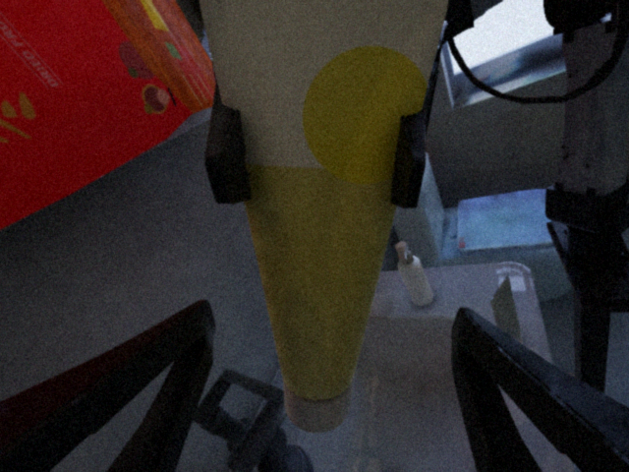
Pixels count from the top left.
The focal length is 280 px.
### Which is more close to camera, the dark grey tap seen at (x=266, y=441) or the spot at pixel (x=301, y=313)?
The spot at pixel (x=301, y=313).

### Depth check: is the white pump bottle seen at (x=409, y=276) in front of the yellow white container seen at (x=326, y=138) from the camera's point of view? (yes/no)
No.

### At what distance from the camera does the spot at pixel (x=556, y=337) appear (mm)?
Approximately 992 millimetres.

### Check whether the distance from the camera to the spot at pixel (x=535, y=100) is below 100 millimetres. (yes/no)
No.

